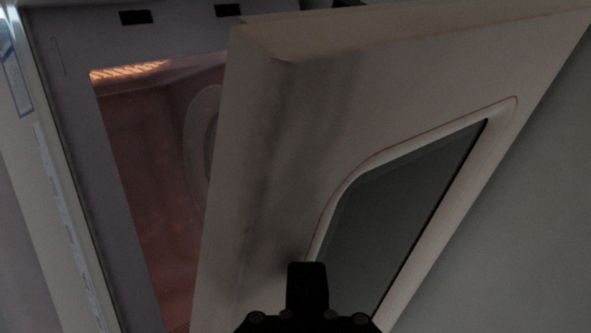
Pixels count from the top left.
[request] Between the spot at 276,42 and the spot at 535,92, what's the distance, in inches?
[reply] 8.8
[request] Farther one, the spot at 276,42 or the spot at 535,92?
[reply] spot at 535,92
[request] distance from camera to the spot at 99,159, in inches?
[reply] 12.3
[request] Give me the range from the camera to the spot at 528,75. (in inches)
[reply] 9.6
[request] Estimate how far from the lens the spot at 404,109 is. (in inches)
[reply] 6.6
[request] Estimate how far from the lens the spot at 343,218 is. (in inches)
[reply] 8.3
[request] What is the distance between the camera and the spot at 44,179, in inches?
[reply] 14.3
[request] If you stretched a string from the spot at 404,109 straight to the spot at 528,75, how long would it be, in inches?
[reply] 4.7
